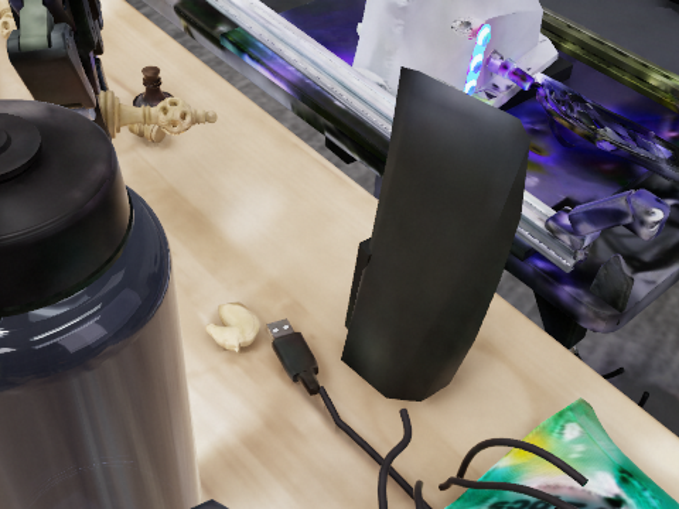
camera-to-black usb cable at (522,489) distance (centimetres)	34
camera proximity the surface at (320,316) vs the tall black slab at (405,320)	tall black slab at (405,320)
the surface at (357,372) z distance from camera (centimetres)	45
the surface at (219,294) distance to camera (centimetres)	49
